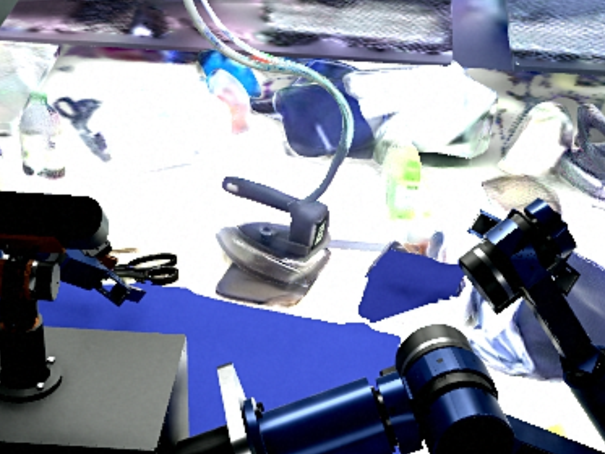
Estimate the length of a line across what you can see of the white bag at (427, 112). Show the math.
Physical size ≈ 25.7 cm
Opposite edges: (365, 119), (496, 105)
Size in the image = √((496 - 365)² + (119 - 105)²) = 132 px
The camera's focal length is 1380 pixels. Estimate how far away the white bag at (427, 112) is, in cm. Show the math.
Depth = focal length · physical size / size in the image = 1380 · 25.7 / 132 = 268.7 cm
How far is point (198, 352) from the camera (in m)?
2.158
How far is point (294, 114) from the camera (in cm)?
278.0
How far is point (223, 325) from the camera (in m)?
2.208
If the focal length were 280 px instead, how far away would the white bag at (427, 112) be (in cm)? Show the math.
Depth = focal length · physical size / size in the image = 280 · 25.7 / 132 = 54.5 cm
